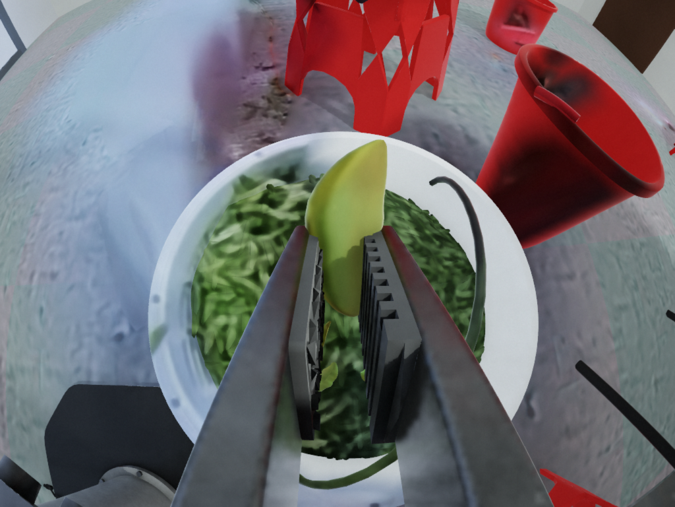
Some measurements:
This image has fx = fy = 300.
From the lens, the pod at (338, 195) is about 58 mm away.
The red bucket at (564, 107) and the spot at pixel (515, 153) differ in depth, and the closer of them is the red bucket at (564, 107).
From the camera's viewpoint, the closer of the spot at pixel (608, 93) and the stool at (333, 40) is the spot at pixel (608, 93).
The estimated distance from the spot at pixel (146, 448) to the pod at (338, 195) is 560 mm.
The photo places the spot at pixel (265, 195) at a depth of 342 mm.
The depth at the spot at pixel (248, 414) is 23 mm.
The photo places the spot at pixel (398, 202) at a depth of 382 mm.
